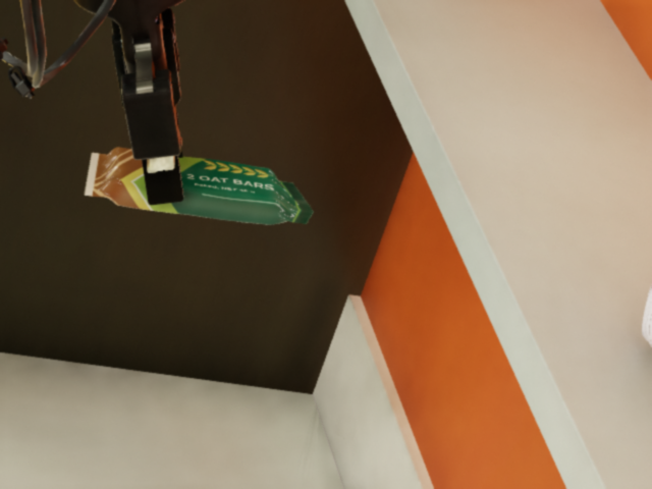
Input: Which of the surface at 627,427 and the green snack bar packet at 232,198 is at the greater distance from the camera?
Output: the green snack bar packet at 232,198
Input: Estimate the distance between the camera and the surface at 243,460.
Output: 1.94m
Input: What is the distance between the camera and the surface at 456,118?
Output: 1.39m
